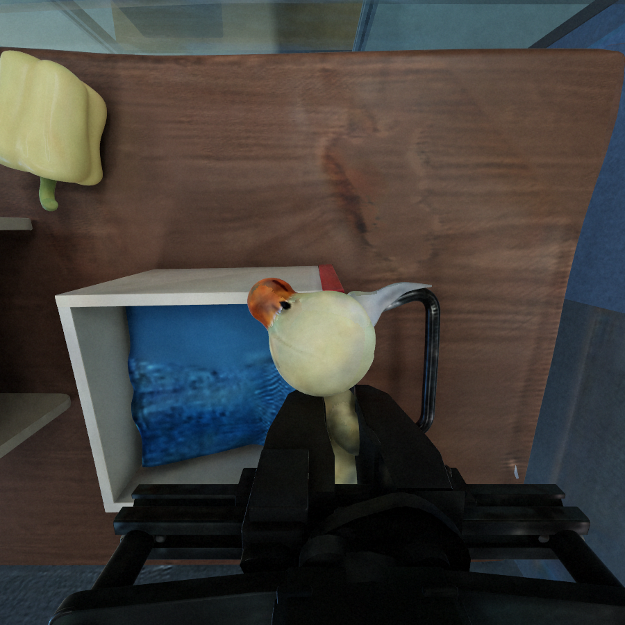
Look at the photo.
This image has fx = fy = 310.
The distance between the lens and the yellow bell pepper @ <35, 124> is 157 millimetres.
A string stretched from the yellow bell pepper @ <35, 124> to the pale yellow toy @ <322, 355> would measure 189 millimetres.
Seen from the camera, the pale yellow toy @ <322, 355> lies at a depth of 82 millimetres.
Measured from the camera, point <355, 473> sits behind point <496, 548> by 37 millimetres.
